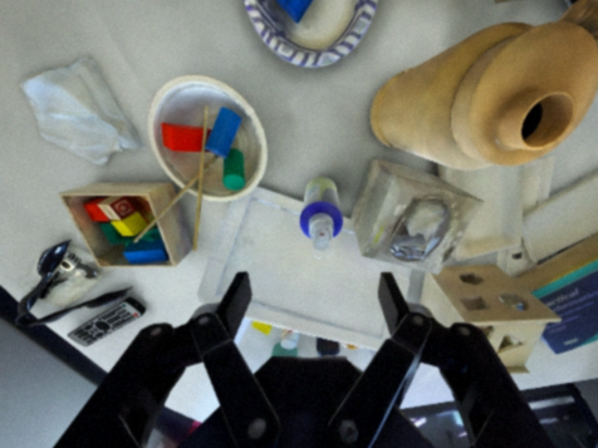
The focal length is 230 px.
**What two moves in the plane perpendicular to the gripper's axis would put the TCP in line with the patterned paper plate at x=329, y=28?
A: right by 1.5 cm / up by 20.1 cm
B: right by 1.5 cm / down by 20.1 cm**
A

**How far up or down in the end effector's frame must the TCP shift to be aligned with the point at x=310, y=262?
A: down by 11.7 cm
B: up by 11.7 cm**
A

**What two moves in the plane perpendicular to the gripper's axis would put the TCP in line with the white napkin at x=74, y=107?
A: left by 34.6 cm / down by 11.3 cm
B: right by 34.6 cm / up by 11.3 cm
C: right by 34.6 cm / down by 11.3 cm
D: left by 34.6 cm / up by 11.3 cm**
D

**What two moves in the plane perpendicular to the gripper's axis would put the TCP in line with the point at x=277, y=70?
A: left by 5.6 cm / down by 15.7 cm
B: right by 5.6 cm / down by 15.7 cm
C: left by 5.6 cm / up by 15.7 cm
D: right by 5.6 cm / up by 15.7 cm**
C

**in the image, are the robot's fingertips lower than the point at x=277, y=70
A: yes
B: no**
A

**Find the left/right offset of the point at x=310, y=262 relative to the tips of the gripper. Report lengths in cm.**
left by 1.3 cm

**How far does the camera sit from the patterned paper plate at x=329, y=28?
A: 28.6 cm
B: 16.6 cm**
A

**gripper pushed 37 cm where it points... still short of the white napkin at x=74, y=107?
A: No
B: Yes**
A

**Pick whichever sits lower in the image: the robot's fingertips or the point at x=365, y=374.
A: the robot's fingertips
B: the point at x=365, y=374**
B

